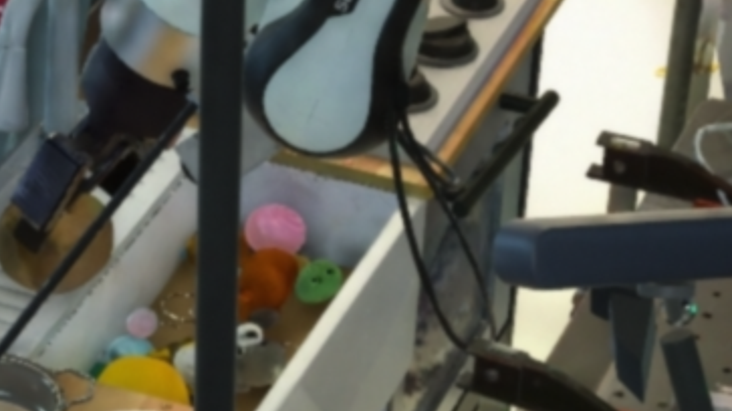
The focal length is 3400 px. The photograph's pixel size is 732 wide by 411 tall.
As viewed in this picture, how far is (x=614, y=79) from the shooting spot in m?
3.732

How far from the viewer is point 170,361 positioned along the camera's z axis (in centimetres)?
231.3

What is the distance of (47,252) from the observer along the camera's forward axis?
7.275 feet

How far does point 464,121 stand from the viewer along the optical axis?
2.491m

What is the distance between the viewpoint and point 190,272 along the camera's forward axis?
2.454 meters

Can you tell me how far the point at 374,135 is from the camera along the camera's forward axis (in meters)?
2.001

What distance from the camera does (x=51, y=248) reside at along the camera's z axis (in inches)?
87.30

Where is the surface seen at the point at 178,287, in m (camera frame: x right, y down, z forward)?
(-0.135, 0.059, 2.440)

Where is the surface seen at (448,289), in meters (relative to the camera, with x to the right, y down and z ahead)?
(0.065, 0.066, 2.667)

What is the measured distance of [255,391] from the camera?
2.333 m

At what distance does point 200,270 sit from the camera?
1337 mm
